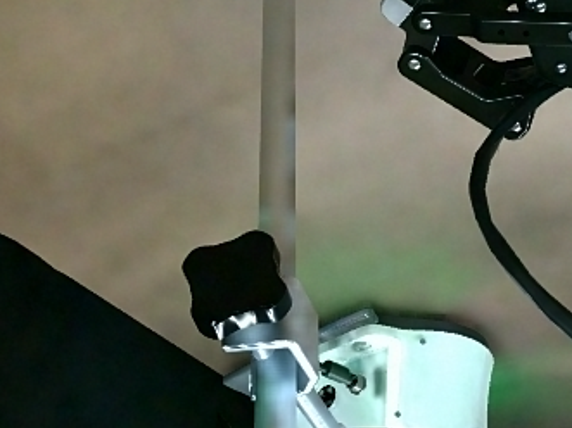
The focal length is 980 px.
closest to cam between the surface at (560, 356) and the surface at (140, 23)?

the surface at (140, 23)

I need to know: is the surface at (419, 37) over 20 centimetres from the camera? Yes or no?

yes

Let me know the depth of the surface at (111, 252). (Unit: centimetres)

77.2 centimetres

